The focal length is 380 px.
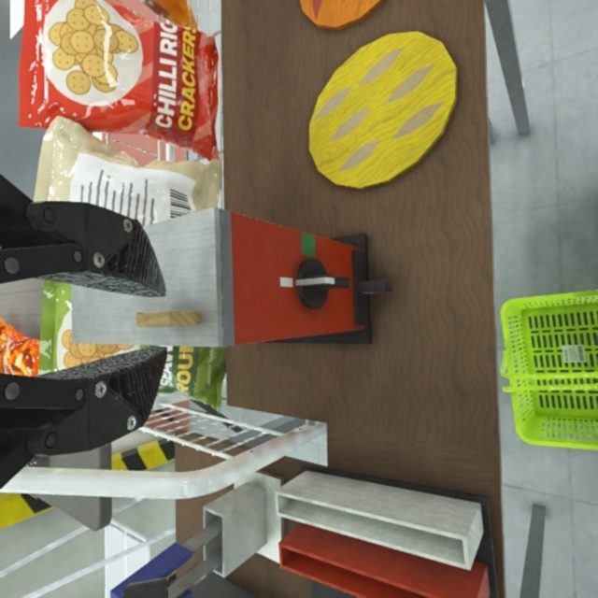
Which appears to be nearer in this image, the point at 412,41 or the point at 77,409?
the point at 77,409

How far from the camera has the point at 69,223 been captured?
0.116 metres

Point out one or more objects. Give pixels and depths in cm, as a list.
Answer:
- red snack bag (120, 64): 42.4 cm
- tall red box (208, 301): 20.6 cm
- green basket (530, 429): 94.4 cm
- brown table (425, 401): 32.6 cm
- snack rack (163, 486): 28.2 cm

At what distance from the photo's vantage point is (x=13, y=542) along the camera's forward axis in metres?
1.273

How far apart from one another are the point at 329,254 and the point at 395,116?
14.7 centimetres

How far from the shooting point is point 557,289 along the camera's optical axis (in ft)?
3.339

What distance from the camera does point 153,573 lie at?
1.034ft

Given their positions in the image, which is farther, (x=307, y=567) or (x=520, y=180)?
(x=520, y=180)

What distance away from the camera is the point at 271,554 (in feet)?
1.356

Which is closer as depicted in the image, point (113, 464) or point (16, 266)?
point (16, 266)

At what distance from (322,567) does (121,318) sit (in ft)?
0.898

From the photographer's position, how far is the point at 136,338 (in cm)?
24.5

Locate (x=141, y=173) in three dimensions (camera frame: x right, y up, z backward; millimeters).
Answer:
(-175, 140, -419)

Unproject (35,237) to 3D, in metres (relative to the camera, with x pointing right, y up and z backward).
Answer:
(-0.082, 0.019, -0.117)

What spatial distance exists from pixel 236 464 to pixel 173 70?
0.441 metres

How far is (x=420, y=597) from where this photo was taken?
0.937 feet

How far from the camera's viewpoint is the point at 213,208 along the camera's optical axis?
205mm

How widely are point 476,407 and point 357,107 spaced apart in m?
0.290
